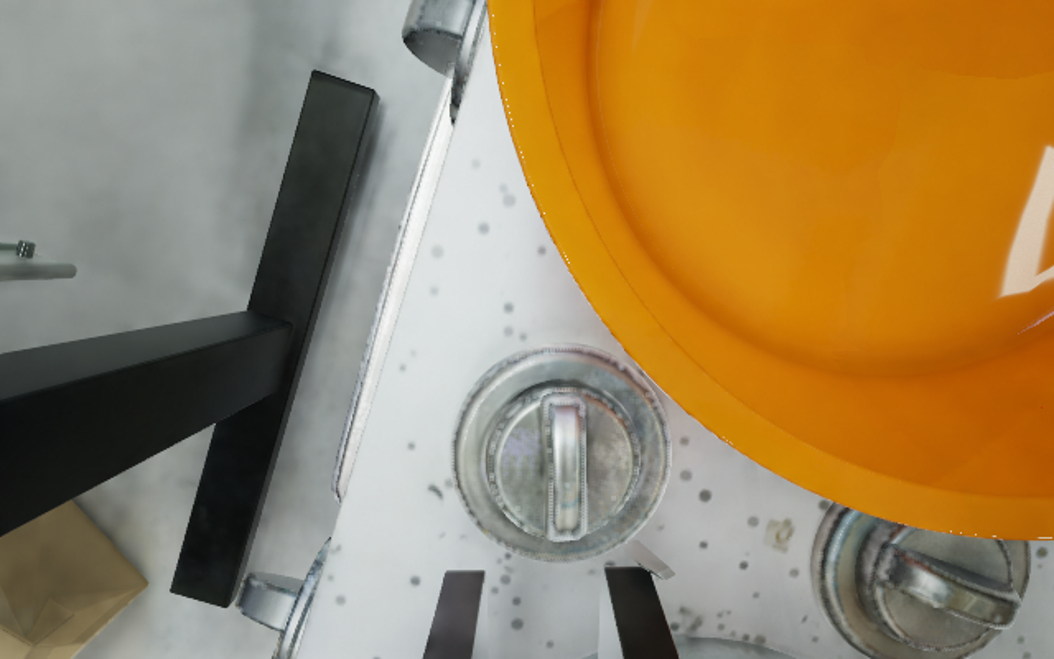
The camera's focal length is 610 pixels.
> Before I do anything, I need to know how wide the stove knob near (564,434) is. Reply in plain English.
Around 37 mm, I'd say.
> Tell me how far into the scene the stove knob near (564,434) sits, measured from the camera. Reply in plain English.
The camera is 128 mm from the stove knob near (564,434).
